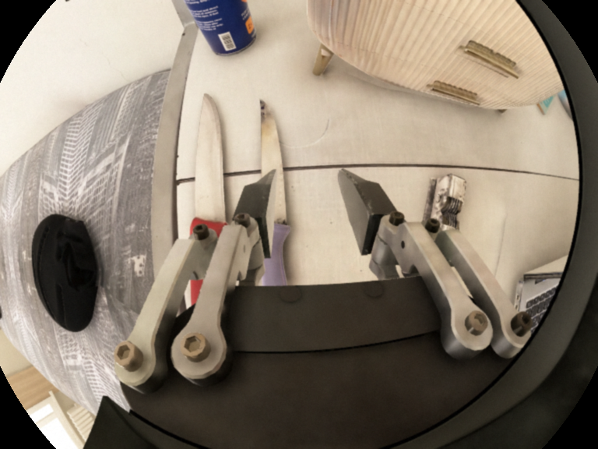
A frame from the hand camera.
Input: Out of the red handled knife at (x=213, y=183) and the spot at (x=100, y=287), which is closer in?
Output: The red handled knife at (x=213, y=183)
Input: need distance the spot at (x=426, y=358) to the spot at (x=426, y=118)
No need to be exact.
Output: 0.23 metres
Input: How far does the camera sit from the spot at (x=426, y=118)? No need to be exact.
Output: 0.19 metres
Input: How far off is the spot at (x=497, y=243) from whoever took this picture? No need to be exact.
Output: 0.19 metres
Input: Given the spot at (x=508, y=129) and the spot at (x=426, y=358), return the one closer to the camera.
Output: The spot at (x=426, y=358)
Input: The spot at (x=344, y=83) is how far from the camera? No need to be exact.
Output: 0.20 metres
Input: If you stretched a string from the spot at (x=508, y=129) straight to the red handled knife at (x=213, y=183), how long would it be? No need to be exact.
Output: 0.36 metres
